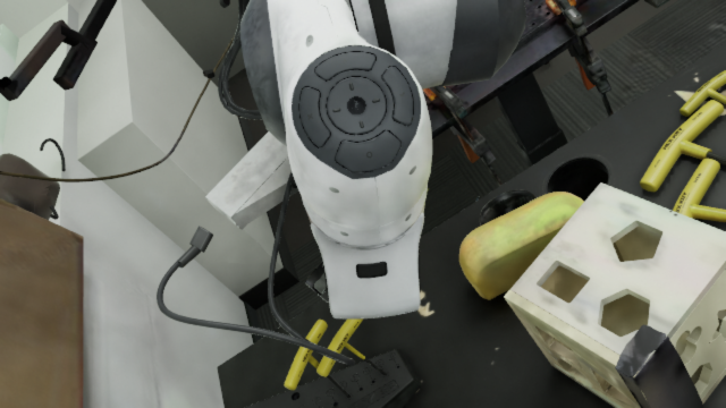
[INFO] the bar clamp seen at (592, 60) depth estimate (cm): 101.6
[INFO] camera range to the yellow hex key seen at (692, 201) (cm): 75.5
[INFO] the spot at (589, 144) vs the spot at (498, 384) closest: spot at (498, 384)
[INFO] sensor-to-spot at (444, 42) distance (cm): 44.6
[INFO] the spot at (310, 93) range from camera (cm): 38.2
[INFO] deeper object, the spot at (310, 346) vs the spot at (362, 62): spot at (310, 346)
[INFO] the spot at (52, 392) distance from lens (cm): 102.4
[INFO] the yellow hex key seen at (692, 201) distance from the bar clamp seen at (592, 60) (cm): 32.8
